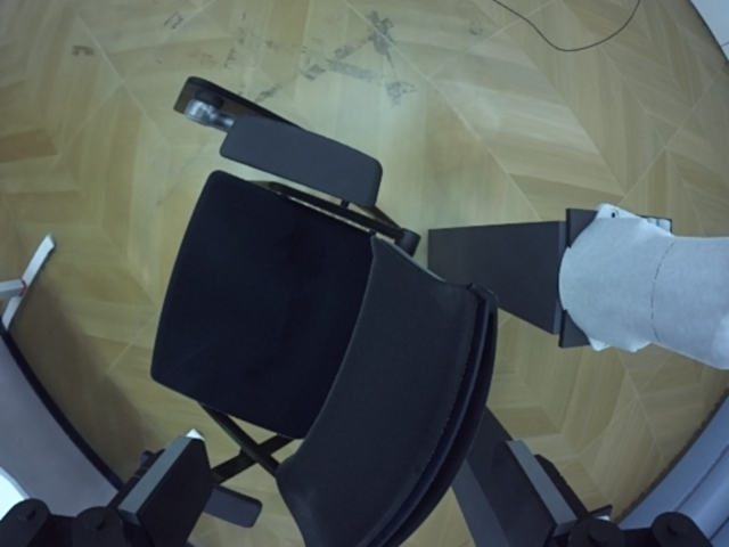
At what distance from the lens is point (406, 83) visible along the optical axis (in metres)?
1.050

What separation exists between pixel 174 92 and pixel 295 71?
441mm

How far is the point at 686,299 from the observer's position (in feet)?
0.653

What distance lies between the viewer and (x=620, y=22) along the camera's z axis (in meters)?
1.040

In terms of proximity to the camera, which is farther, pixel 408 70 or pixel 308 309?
pixel 408 70

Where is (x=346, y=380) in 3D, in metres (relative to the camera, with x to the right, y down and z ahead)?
(-0.025, 0.149, 0.479)

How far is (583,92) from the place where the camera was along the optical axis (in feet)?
3.521

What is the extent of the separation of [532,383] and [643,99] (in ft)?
4.328

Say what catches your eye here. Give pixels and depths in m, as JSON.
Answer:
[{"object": "black chair", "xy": [386, 438], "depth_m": 0.386}]

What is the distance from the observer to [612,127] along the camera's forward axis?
1.092 meters

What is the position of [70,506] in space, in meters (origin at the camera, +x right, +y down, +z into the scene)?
(-1.161, 0.919, 0.831)

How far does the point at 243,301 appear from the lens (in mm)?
623

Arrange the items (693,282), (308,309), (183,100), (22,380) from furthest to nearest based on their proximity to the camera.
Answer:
1. (22,380)
2. (308,309)
3. (183,100)
4. (693,282)

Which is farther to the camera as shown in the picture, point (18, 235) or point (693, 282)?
point (18, 235)

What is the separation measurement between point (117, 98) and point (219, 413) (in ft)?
3.913

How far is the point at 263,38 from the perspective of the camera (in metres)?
1.008

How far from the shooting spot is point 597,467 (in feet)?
4.122

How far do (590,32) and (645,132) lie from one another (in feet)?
1.606
